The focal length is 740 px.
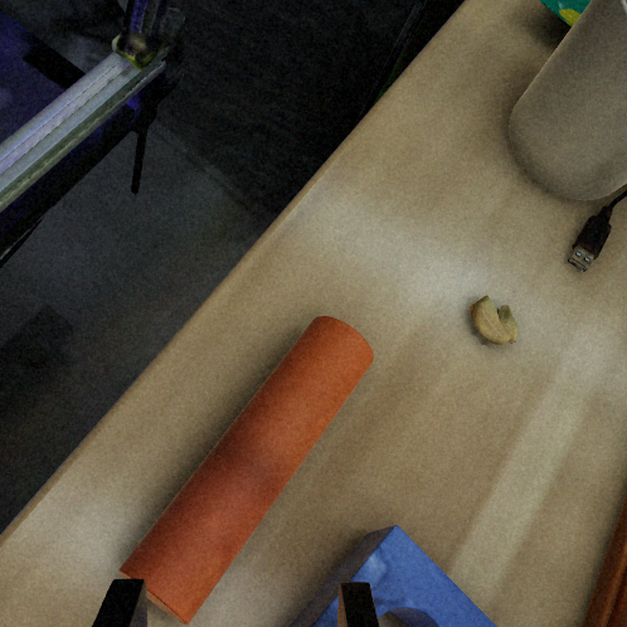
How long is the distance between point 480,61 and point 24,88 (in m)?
0.325

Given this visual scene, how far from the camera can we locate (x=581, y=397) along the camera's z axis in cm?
42.3

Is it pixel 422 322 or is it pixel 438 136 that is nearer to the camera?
pixel 422 322

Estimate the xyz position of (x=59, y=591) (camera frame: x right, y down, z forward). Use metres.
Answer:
(-0.109, 0.119, 0.309)

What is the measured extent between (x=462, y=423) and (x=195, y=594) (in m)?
0.170

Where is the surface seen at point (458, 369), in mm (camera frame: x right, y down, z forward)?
(79, 31, 407)

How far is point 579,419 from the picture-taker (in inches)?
16.41

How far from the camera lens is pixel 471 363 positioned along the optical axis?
0.411 meters

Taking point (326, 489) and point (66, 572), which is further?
point (326, 489)

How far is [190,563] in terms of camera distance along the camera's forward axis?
0.295 meters

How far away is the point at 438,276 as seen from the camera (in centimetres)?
42.6

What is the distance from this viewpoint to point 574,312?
44.4 centimetres

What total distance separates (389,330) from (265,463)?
11.9cm

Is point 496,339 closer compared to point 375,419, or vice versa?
point 375,419

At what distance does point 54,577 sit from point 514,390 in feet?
0.832

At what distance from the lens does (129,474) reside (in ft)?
1.101

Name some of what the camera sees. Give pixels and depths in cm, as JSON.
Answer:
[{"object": "orange-red foam cylinder", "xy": [306, 384], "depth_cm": 33.8}, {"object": "black cable", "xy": [591, 243], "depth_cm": 45.6}]

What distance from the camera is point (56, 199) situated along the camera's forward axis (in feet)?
1.760
